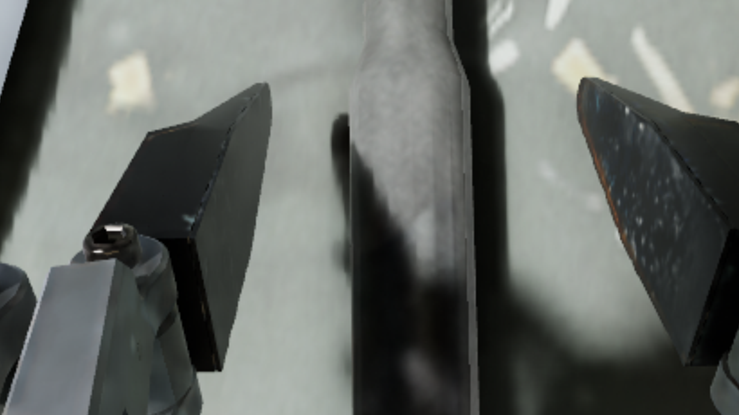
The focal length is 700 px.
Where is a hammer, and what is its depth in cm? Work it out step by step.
Pixel: (419, 199)
Edges: (349, 180), (471, 178)
Apparent size = sqrt((471 - 349)**2 + (180 - 178)**2) = 122 px
Real size ~ 2.3 cm
Depth = focal length * real size / apparent size = 700 * 2.3 / 122 = 13.2 cm
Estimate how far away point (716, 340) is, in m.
0.08
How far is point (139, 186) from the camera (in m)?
0.08
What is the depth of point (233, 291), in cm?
9.4
